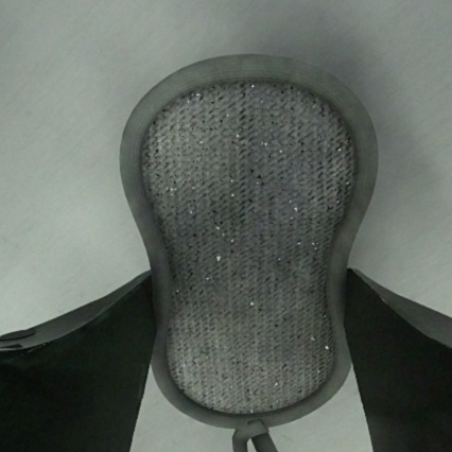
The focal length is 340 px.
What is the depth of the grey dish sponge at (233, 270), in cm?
14.1
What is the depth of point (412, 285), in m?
0.21
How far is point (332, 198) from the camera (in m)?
0.13
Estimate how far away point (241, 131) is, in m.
0.12
